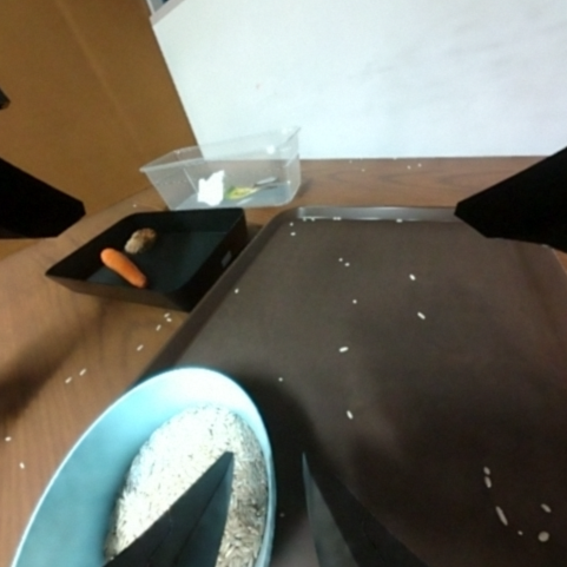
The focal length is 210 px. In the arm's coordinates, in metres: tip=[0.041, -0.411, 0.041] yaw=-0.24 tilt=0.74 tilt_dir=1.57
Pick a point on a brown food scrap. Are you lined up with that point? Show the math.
Brown food scrap: at (138, 242)
Going straight down, the gripper lands at: (271, 465)
Offset right in the picture ≈ -0.240 m
Offset up in the picture ≈ 0.300 m
Picture right, in the arm's axes = (cos(yaw), sin(yaw)) = (cos(-0.24), sin(-0.24)) = (0.971, -0.238)
Picture up, in the arm's axes = (-sin(yaw), cos(yaw)) = (0.238, 0.971)
Move = offset right × picture right + offset up × picture up = -0.240 × (0.971, -0.238) + 0.300 × (0.238, 0.971) = (-0.162, 0.348) m
New position = tip + move = (0.041, -0.411) + (-0.162, 0.348) = (-0.121, -0.063) m
Length of the move = √((-0.162)² + 0.348²) = 0.384 m
Lined up (within 0.02 m)? 0.384 ≥ 0.02, so no
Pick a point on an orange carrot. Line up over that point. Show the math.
Orange carrot: at (113, 259)
Going straight down, the gripper lands at: (271, 465)
Offset right in the picture ≈ -0.252 m
Offset up in the picture ≈ 0.245 m
Picture right, in the arm's axes = (cos(yaw), sin(yaw)) = (cos(-0.24), sin(-0.24)) = (0.971, -0.238)
Picture up, in the arm's axes = (-sin(yaw), cos(yaw)) = (0.238, 0.971)
Move = offset right × picture right + offset up × picture up = -0.252 × (0.971, -0.238) + 0.245 × (0.238, 0.971) = (-0.186, 0.298) m
New position = tip + move = (0.041, -0.411) + (-0.186, 0.298) = (-0.145, -0.113) m
Length of the move = √((-0.186)² + 0.298²) = 0.351 m
Lined up before moving (within 0.02 m)? 0.351 ≥ 0.02, so no
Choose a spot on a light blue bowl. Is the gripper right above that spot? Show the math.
Light blue bowl: at (93, 482)
Going straight down, the gripper lands at: (271, 465)
Offset right in the picture ≈ -0.111 m
Offset up in the picture ≈ -0.005 m
Picture right, in the arm's axes = (cos(yaw), sin(yaw)) = (cos(-0.24), sin(-0.24)) = (0.971, -0.238)
Picture up, in the arm's axes = (-sin(yaw), cos(yaw)) = (0.238, 0.971)
Move = offset right × picture right + offset up × picture up = -0.111 × (0.971, -0.238) + (-0.005) × (0.238, 0.971) = (-0.109, 0.022) m
New position = tip + move = (0.041, -0.411) + (-0.109, 0.022) = (-0.068, -0.389) m
Length of the move = √((-0.109)² + 0.022²) = 0.111 m
Lined up (within 0.02 m)? 0.111 ≥ 0.02, so no
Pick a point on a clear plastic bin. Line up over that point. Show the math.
Clear plastic bin: at (261, 178)
Going straight down, the gripper lands at: (271, 465)
Offset right in the picture ≈ -0.019 m
Offset up in the picture ≈ 0.385 m
Picture right, in the arm's axes = (cos(yaw), sin(yaw)) = (cos(-0.24), sin(-0.24)) = (0.971, -0.238)
Picture up, in the arm's axes = (-sin(yaw), cos(yaw)) = (0.238, 0.971)
Move = offset right × picture right + offset up × picture up = -0.019 × (0.971, -0.238) + 0.385 × (0.238, 0.971) = (0.073, 0.378) m
New position = tip + move = (0.041, -0.411) + (0.073, 0.378) = (0.114, -0.033) m
Length of the move = √(0.073² + 0.378²) = 0.385 m
Lined up before moving (within 0.02 m)? 0.385 ≥ 0.02, so no
